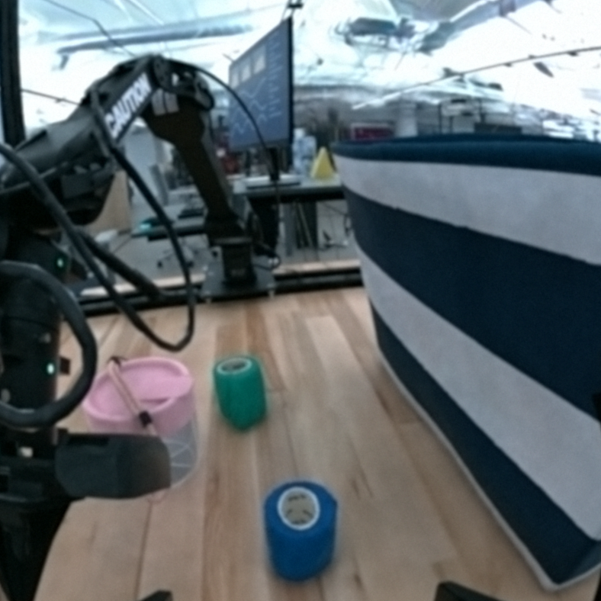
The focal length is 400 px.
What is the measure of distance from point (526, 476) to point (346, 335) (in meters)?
0.37

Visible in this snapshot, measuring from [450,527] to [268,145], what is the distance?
107.1 cm

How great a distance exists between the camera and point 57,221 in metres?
0.14

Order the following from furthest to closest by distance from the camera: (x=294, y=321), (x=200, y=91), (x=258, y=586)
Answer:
(x=294, y=321) → (x=200, y=91) → (x=258, y=586)

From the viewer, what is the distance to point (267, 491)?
0.946 ft

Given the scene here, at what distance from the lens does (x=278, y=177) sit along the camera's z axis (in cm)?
125.3

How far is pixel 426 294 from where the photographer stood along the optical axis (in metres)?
0.24

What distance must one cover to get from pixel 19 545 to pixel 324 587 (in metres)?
0.18

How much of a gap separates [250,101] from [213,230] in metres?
0.79

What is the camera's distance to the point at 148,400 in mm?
269

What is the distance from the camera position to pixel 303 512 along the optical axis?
231 millimetres

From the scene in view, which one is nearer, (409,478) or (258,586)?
(258,586)

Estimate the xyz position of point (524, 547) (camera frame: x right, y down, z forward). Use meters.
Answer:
(0.151, 0.157, 0.195)

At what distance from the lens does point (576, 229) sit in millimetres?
113

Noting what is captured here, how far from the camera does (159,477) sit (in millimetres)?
164

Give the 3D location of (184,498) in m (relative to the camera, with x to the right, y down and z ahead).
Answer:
(-0.092, 0.158, 0.280)

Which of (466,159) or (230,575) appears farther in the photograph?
(230,575)
